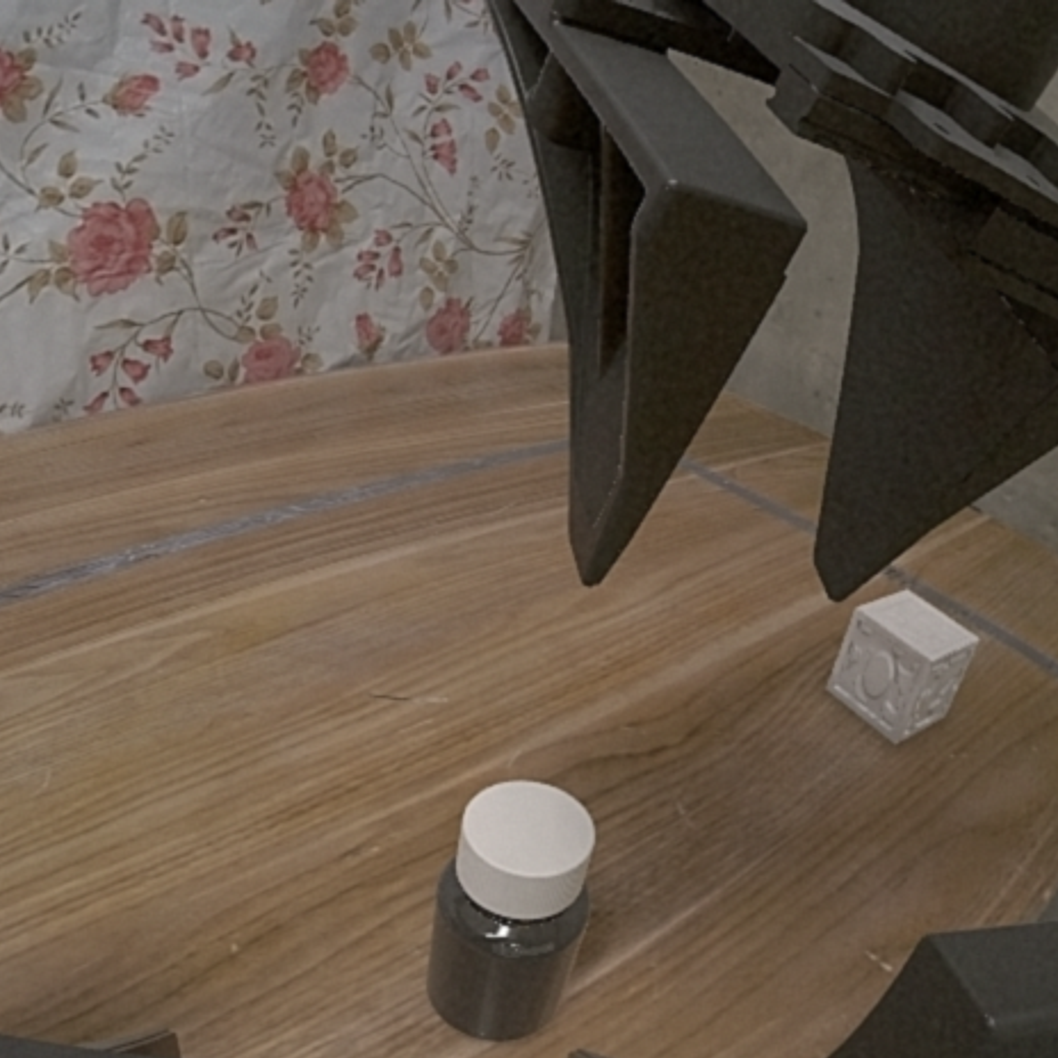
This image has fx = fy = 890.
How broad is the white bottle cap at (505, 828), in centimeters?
3.6
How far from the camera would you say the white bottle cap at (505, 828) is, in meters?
0.239
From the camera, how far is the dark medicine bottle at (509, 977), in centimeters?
24.4
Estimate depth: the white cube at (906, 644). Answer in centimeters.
38.5
